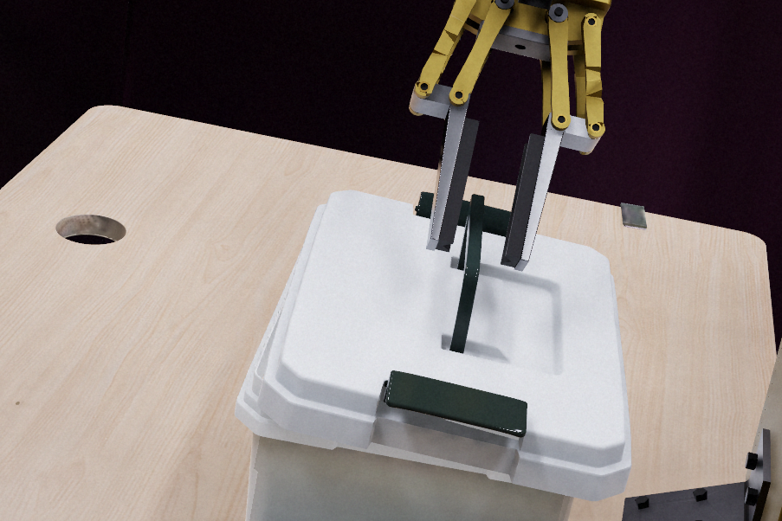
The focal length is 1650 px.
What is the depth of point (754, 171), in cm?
230.9
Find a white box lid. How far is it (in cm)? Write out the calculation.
Pixel: (405, 330)
Endpoints: (288, 290), (624, 369)
Apparent span = sqrt((624 - 288)**2 + (369 - 290)**2) = 345 px
Actual span ~ 17.6 cm
Distance from the camera = focal length * actual span / apparent span = 1650 * 17.6 / 345 = 84.2 cm
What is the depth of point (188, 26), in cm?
240.3
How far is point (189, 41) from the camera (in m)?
2.409
